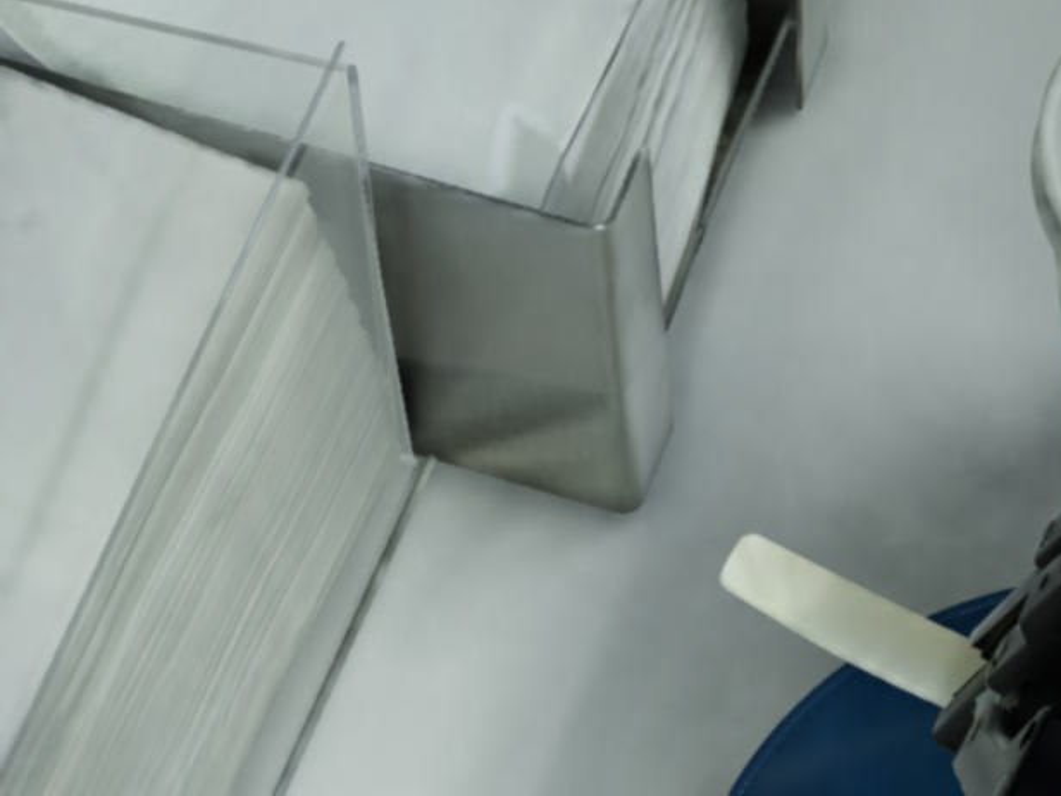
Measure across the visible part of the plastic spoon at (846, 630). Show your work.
Physical size ~ 1.4 cm
Edge pixels: (835, 654), (867, 589)
Size in the image = sqrt((867 - 835)**2 + (654 - 589)**2) = 72 px
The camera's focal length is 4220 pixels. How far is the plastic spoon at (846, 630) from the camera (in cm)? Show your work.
Depth = focal length * physical size / size in the image = 4220 * 1.4 / 72 = 82.1 cm
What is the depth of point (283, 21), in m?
0.875
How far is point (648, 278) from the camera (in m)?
0.874
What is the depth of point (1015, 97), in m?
0.980
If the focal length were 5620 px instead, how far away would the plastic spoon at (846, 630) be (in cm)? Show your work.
Depth = focal length * physical size / size in the image = 5620 * 1.4 / 72 = 109.3 cm
